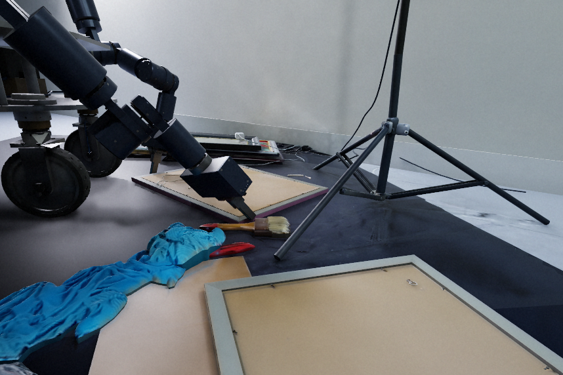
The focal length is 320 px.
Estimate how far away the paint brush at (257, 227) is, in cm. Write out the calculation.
Real span ≈ 20.1 cm
Edges: (199, 227), (290, 227)
Apparent span = 290 - 199 = 91 px
Depth = focal length × real span / apparent span = 320 × 20.1 / 91 = 70.7 cm
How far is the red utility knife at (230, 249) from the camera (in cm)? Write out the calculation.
Real span ≈ 8.5 cm
Edges: (213, 252), (254, 245)
Apparent span = √((254 - 213)² + (252 - 245)²) = 42 px
Depth = focal length × real span / apparent span = 320 × 8.5 / 42 = 64.8 cm
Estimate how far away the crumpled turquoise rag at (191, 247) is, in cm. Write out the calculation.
Real span ≈ 12.5 cm
Edges: (149, 241), (215, 251)
Apparent span = √((215 - 149)² + (251 - 241)²) = 67 px
Depth = focal length × real span / apparent span = 320 × 12.5 / 67 = 59.7 cm
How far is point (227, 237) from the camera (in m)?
0.694
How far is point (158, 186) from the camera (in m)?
0.945
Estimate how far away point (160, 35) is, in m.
1.917
